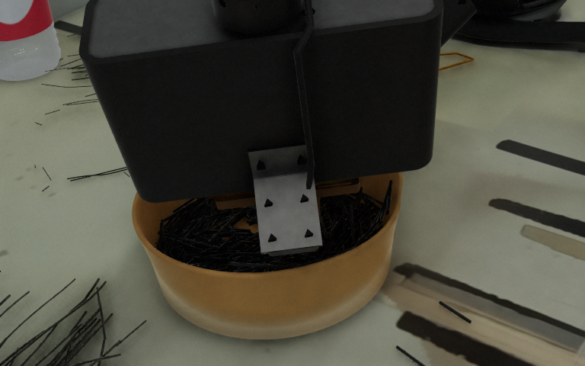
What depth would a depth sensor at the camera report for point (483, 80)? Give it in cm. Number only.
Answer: 62.4
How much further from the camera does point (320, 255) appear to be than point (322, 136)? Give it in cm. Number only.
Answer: 8.3
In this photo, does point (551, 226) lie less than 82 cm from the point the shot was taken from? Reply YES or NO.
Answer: YES
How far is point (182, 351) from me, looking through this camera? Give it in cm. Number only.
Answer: 40.6
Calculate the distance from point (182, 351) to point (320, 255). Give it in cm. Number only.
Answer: 8.8
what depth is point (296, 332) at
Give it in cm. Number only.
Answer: 40.6
